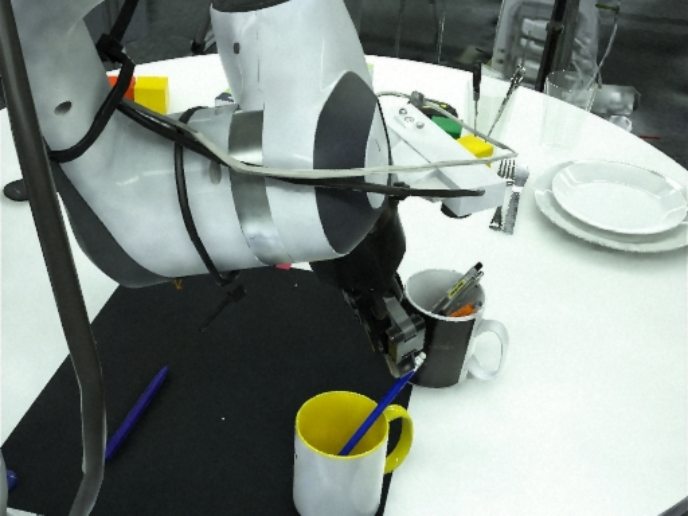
How far away from the viewer does the silver black pen at (475,281) sit (centimeters)?
=> 96.5
Which one is less deep in the scene, point (296,340) or the empty clear glass at (569,86)?
=> point (296,340)
Find out if the silver knife at (520,182) is farther than 200 cm from the camera
=> No.
Which is farther from the spot the photo was taken from, the small white plate at (608,196) or the blue pen at (122,433)?
=> small white plate
